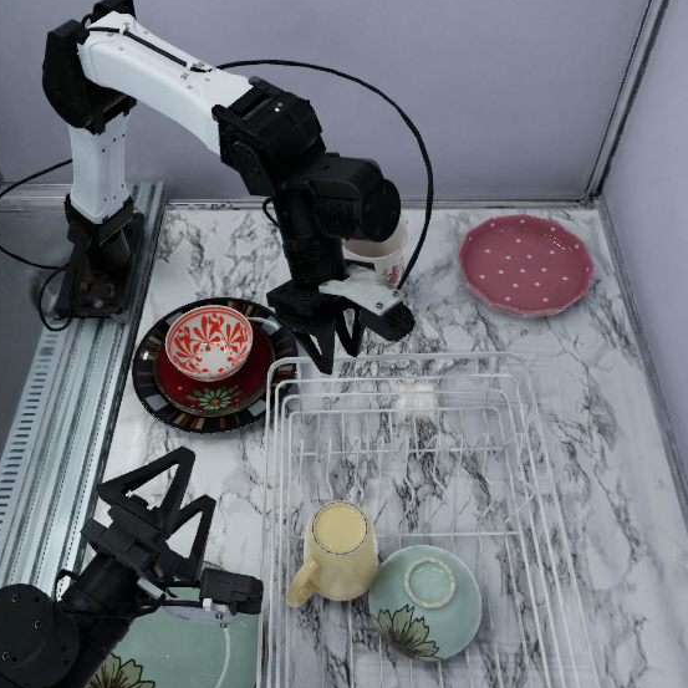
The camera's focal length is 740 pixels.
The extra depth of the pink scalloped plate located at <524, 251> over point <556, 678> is 356 millimetres.
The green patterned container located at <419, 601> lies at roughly 741 millimetres from the camera.
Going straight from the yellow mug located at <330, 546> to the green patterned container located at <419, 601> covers 104 millimetres.
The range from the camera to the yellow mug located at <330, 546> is 737 millimetres.
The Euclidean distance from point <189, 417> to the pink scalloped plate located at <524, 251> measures 564 millimetres.
